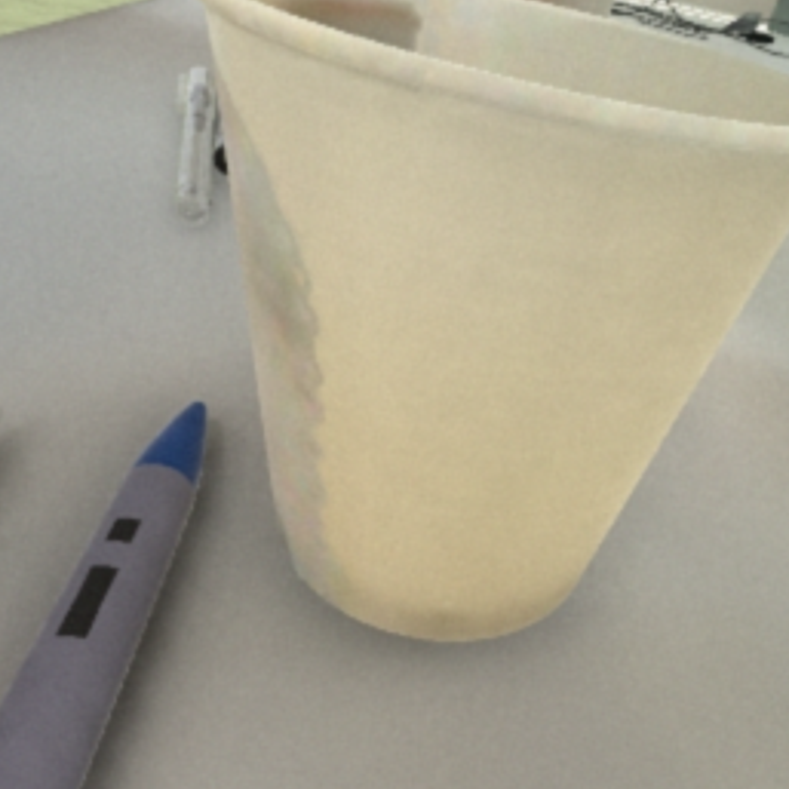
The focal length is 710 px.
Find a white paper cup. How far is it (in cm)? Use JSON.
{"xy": [462, 256], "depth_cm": 5.7}
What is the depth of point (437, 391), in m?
0.07
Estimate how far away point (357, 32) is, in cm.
9.6
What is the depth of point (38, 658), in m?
0.07
